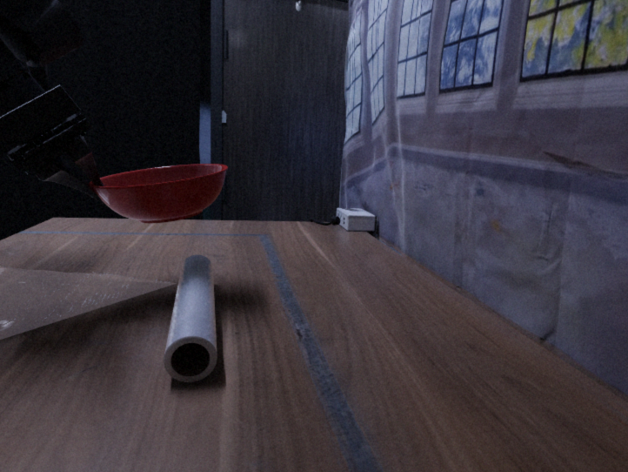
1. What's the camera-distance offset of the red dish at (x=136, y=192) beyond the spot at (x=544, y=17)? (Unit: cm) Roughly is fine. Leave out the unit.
8
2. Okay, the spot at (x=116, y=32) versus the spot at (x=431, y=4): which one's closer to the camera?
spot at (x=431, y=4)
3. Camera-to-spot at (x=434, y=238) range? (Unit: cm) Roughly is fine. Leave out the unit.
84
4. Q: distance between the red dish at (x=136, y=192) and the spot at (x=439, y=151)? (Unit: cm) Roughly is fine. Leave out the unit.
46
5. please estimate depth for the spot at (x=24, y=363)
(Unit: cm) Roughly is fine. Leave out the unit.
47
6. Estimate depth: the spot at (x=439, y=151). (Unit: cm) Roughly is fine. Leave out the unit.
79
